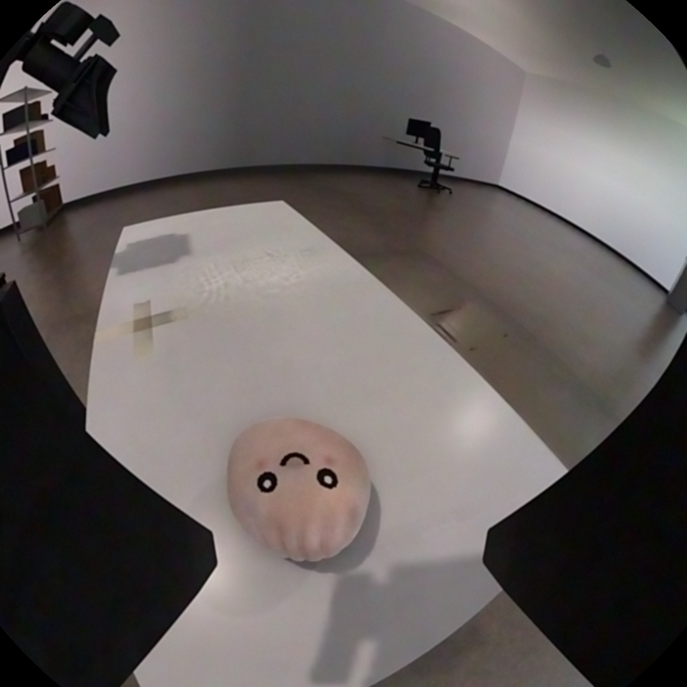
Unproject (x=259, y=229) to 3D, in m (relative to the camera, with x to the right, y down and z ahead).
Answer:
(-0.159, -0.215, 0.540)

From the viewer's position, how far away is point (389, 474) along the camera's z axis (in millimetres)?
221

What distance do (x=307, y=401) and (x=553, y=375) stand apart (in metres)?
1.722

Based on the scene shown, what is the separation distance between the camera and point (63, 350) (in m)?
1.137

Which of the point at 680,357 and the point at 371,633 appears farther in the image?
the point at 371,633

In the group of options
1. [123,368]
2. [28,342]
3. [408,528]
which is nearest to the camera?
[408,528]

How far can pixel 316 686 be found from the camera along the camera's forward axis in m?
0.098

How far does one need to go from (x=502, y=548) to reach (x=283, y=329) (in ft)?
0.998

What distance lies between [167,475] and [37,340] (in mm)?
603

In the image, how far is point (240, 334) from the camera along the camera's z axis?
0.319 metres

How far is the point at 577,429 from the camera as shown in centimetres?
118.0

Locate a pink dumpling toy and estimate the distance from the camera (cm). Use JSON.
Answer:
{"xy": [314, 482], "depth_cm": 14.1}

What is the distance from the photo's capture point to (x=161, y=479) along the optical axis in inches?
7.41

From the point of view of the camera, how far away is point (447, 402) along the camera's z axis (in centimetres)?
28.2

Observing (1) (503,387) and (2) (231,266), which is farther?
(1) (503,387)

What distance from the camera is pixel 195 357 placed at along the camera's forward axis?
0.936 ft

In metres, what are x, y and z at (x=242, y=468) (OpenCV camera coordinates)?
(-0.054, 0.066, 0.148)

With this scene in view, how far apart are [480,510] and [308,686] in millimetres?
179
